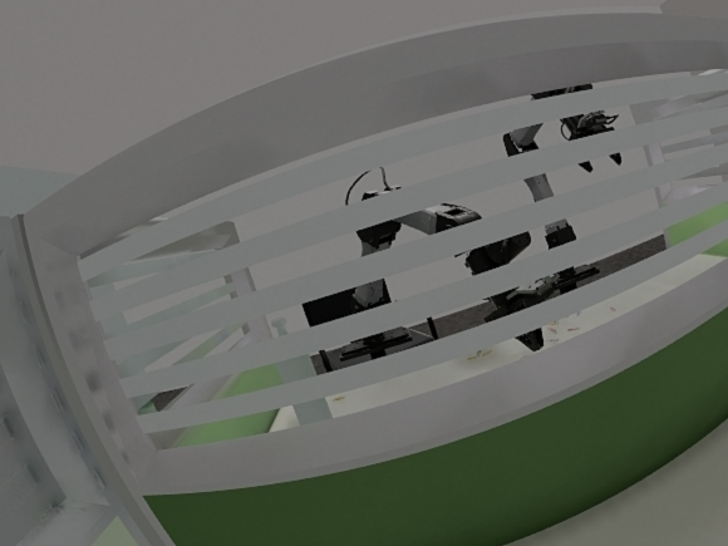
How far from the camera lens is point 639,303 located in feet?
2.217

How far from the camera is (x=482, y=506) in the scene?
283 mm

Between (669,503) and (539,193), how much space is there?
92.5 centimetres

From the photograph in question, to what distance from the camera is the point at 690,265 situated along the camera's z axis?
720mm

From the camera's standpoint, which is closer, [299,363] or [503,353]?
[299,363]

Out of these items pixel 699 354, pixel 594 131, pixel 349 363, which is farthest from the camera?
pixel 349 363

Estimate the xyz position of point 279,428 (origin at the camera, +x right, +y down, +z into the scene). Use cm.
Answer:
(-16.8, 31.7, 70.0)

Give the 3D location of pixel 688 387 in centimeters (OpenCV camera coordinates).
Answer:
(33.8, 11.5, 27.3)

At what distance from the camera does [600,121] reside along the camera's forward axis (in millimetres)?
664

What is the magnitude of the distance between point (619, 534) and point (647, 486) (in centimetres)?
6.8

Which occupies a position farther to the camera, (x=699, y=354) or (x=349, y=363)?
(x=349, y=363)

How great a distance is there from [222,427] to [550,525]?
479 mm

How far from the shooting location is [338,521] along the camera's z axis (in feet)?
0.931

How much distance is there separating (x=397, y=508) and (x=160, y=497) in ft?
0.753

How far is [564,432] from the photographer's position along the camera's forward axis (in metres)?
0.274

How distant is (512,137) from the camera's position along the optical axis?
39.77 inches

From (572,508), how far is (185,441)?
1.531ft

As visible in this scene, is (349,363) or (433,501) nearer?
(433,501)

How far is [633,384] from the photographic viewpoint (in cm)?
27.0

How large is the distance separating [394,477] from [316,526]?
91mm

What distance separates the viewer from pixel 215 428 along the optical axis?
0.504m

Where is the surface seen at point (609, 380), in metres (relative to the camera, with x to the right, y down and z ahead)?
(0.215, 0.092, 0.269)

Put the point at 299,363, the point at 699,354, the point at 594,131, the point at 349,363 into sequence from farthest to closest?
the point at 349,363
the point at 594,131
the point at 299,363
the point at 699,354
